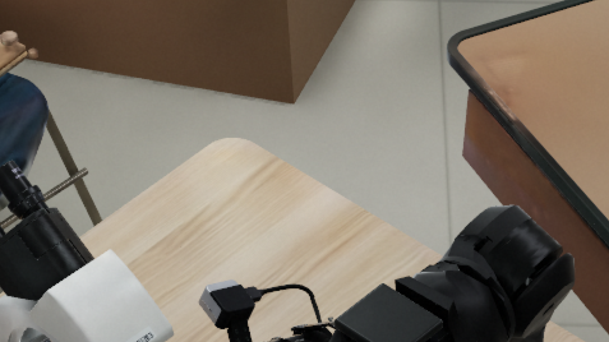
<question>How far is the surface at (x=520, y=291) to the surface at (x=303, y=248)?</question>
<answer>Around 0.78 meters.</answer>
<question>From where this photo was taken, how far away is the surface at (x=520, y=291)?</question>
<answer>Around 2.17 meters.</answer>
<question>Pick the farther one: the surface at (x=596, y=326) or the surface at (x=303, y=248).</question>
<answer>The surface at (x=596, y=326).</answer>
